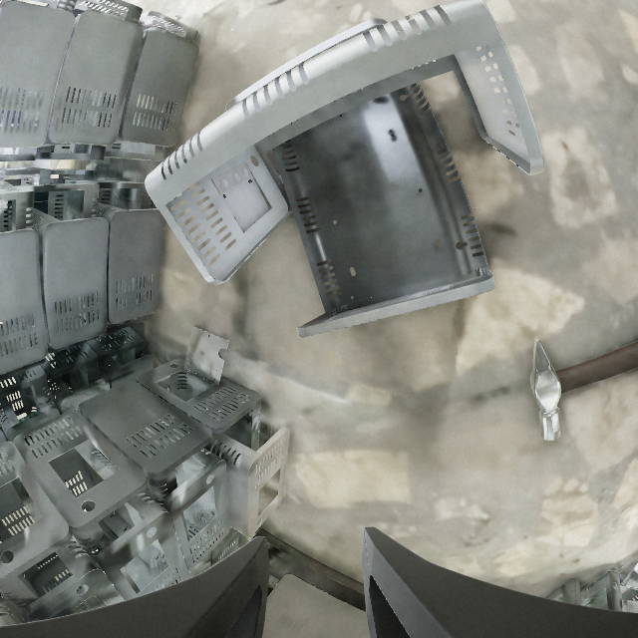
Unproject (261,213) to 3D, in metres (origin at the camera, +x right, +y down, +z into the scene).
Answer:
(-0.064, -0.118, 0.353)

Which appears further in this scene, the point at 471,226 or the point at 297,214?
the point at 297,214

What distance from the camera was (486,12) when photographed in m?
0.10

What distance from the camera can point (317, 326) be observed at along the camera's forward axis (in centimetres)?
29.7

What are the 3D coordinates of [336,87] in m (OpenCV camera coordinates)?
(0.009, -0.122, 0.144)

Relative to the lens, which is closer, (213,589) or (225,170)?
(213,589)

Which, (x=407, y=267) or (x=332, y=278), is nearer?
(x=407, y=267)

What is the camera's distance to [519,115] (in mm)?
125

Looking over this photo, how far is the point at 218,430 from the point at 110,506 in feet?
0.59

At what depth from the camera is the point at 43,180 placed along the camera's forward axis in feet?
1.55

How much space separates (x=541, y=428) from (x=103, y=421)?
0.54 metres

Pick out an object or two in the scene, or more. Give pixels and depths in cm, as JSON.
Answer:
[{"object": "grey metal chassis", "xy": [214, 158], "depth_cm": 18.8}]

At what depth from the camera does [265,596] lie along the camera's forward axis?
66 millimetres

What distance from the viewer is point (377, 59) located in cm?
12.9

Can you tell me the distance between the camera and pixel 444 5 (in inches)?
4.09

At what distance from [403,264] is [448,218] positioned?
0.234 feet

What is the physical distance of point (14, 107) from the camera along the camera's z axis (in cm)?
20.4

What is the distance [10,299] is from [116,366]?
26.3 centimetres
